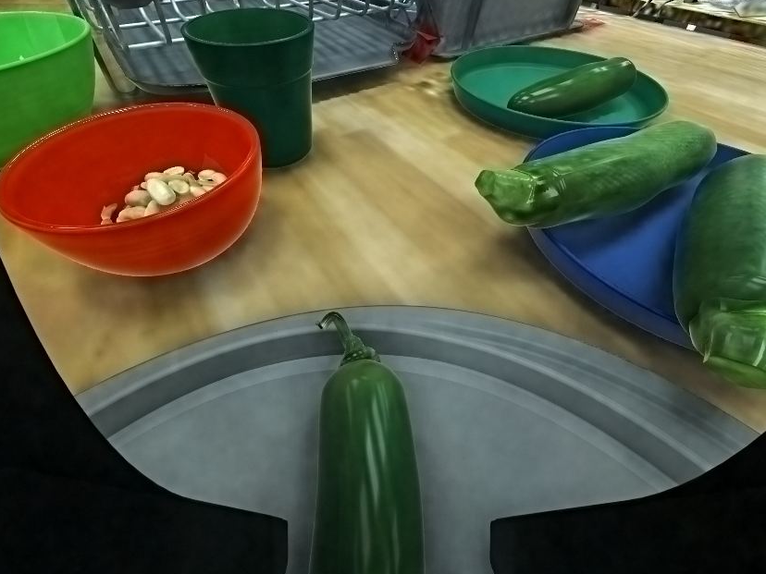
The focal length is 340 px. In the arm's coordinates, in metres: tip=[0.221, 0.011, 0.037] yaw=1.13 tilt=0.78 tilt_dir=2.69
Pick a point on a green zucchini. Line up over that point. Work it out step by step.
Green zucchini: at (736, 212)
Going straight down, the gripper lands at: (385, 541)
Gap right in the image ~ 0.147 m
Gap up in the image ~ 0.101 m
Image right, in the arm's axes = (cos(yaw), sin(yaw)) = (cos(1.13), sin(1.13)) = (0.427, 0.904)
Image up, in the arm's axes = (-sin(yaw), cos(yaw)) = (-0.904, 0.427)
Move = gap right * image right + gap up * image up = 0.147 * (0.427, 0.904) + 0.101 * (-0.904, 0.427) = (-0.029, 0.176) m
Goal = tip + move = (0.221, 0.011) + (-0.029, 0.176) = (0.192, 0.187) m
Distance to move = sqrt((-0.029)**2 + 0.176**2) = 0.178 m
Lined up before moving (within 0.02 m)? 0.178 >= 0.02, so no
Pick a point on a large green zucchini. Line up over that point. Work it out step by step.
Large green zucchini: at (609, 171)
Going straight down, the gripper lands at: (385, 541)
Gap right in the image ~ 0.108 m
Gap up in the image ~ 0.130 m
Image right, in the arm's axes = (cos(yaw), sin(yaw)) = (cos(1.13), sin(1.13)) = (0.427, 0.904)
Image up, in the arm's axes = (-sin(yaw), cos(yaw)) = (-0.904, 0.427)
Move = gap right * image right + gap up * image up = 0.108 * (0.427, 0.904) + 0.130 * (-0.904, 0.427) = (-0.071, 0.153) m
Goal = tip + move = (0.221, 0.011) + (-0.071, 0.153) = (0.150, 0.164) m
Distance to move = sqrt((-0.071)**2 + 0.153**2) = 0.169 m
Lined up before moving (within 0.02 m)? 0.169 >= 0.02, so no
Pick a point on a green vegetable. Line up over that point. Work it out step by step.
Green vegetable: at (616, 71)
Going straight down, the gripper lands at: (385, 541)
Gap right in the image ~ 0.204 m
Gap up in the image ~ 0.299 m
Image right, in the arm's axes = (cos(yaw), sin(yaw)) = (cos(1.13), sin(1.13)) = (0.427, 0.904)
Image up, in the arm's axes = (-sin(yaw), cos(yaw)) = (-0.904, 0.427)
Move = gap right * image right + gap up * image up = 0.204 * (0.427, 0.904) + 0.299 * (-0.904, 0.427) = (-0.183, 0.312) m
Goal = tip + move = (0.221, 0.011) + (-0.183, 0.312) = (0.038, 0.323) m
Distance to move = sqrt((-0.183)**2 + 0.312**2) = 0.362 m
Lined up before moving (within 0.02 m)? 0.362 >= 0.02, so no
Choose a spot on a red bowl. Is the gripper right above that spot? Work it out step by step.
Red bowl: at (102, 152)
Going straight down, the gripper lands at: (385, 541)
Gap right in the image ~ -0.154 m
Gap up in the image ~ 0.166 m
Image right, in the arm's axes = (cos(yaw), sin(yaw)) = (cos(1.13), sin(1.13)) = (0.427, 0.904)
Image up, in the arm's axes = (-sin(yaw), cos(yaw)) = (-0.904, 0.427)
Move = gap right * image right + gap up * image up = -0.154 * (0.427, 0.904) + 0.166 * (-0.904, 0.427) = (-0.216, -0.068) m
Goal = tip + move = (0.221, 0.011) + (-0.216, -0.068) = (0.005, -0.057) m
Distance to move = sqrt((-0.216)**2 + (-0.068)**2) = 0.226 m
Lined up (within 0.02 m)? 0.226 >= 0.02, so no
